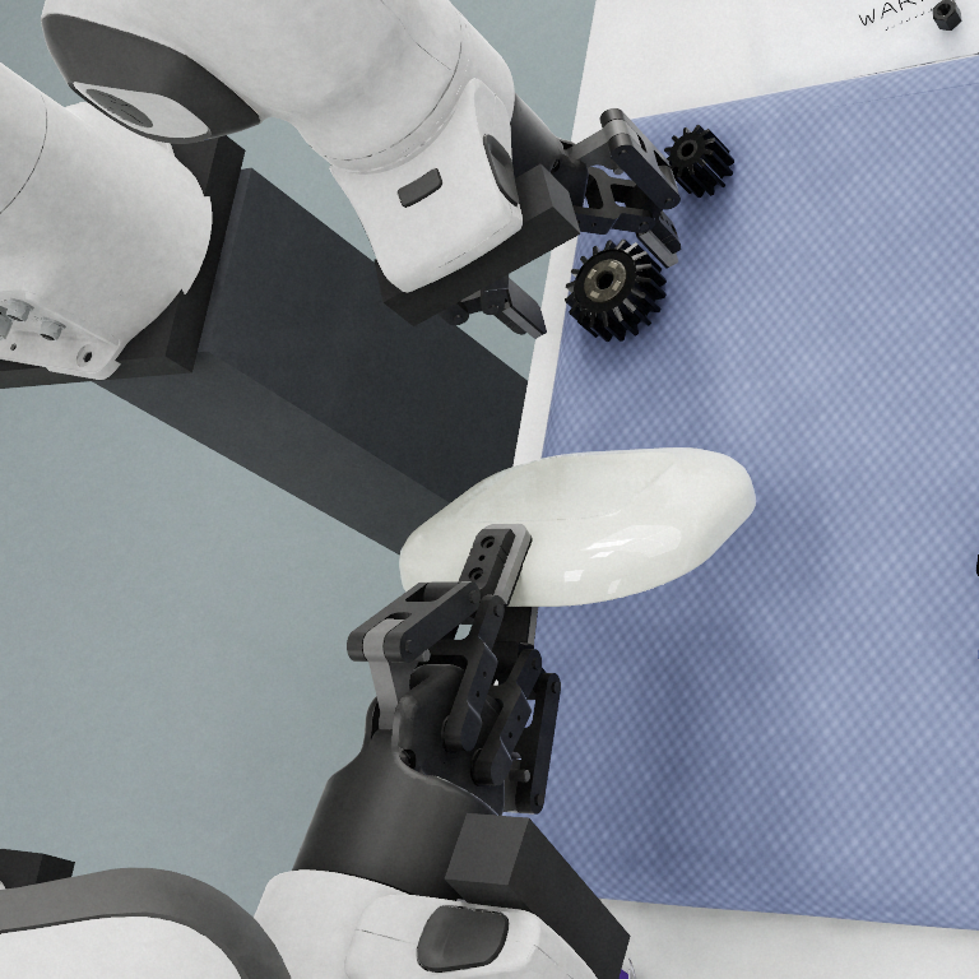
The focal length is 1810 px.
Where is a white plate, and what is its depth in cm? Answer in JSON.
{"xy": [652, 542], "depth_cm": 73.5}
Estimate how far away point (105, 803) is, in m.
2.072
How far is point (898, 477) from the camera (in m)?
0.853
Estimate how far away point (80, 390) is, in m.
2.351
